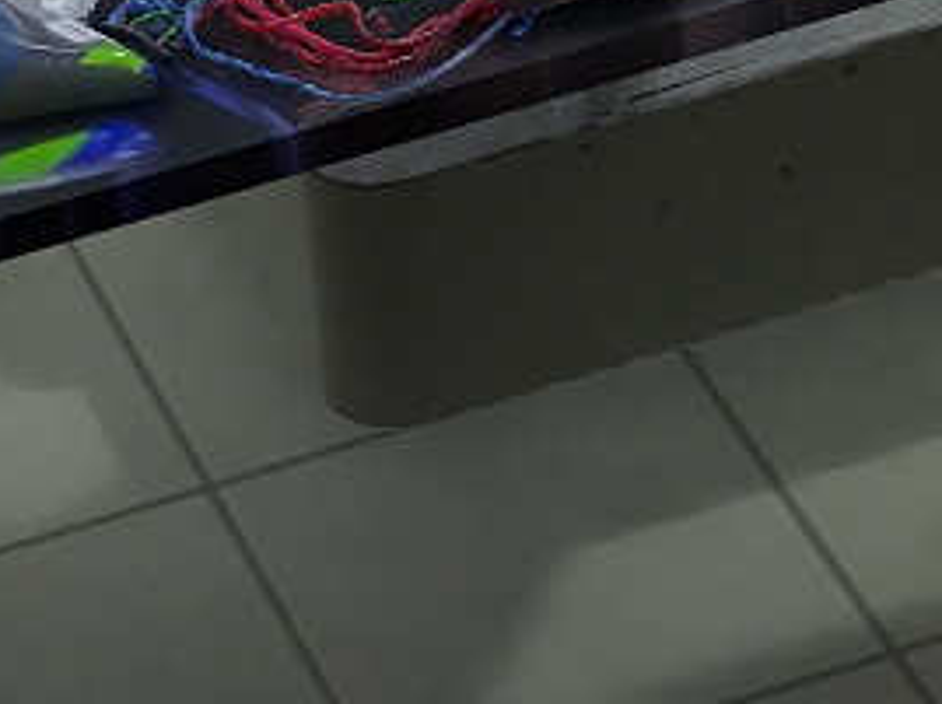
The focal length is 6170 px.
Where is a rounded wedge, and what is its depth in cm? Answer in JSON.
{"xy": [61, 68], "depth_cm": 291.6}
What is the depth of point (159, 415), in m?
3.88
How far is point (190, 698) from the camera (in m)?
3.67
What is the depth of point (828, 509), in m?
3.74
